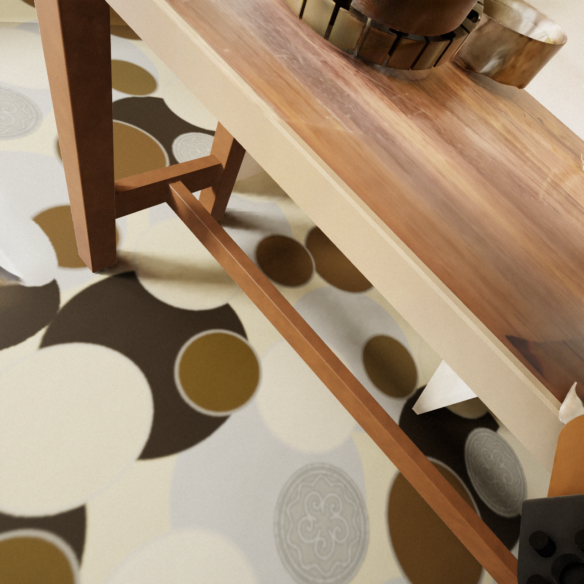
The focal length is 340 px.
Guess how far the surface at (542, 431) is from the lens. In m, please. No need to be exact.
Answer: 0.11m
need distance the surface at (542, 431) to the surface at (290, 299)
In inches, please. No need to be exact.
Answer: 22in
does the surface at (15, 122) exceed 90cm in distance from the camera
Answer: No
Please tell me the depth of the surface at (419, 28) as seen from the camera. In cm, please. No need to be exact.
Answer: 17cm
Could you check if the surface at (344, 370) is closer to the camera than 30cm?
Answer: No
